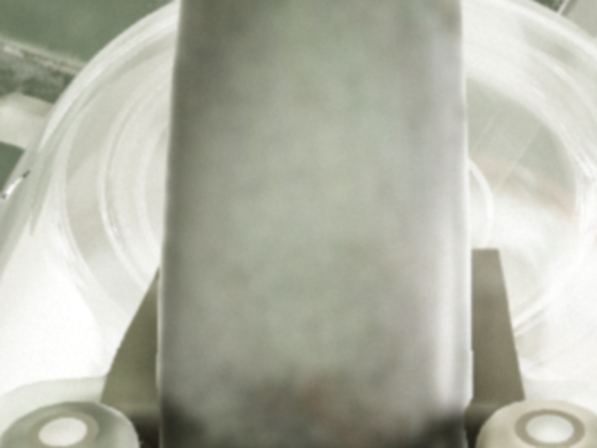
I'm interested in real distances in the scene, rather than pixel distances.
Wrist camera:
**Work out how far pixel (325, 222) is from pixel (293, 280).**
0.6 cm

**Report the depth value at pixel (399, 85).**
11.7 cm

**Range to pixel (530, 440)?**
10.5 cm

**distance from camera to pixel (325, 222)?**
11.2 cm

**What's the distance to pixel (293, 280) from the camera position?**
11.1 cm

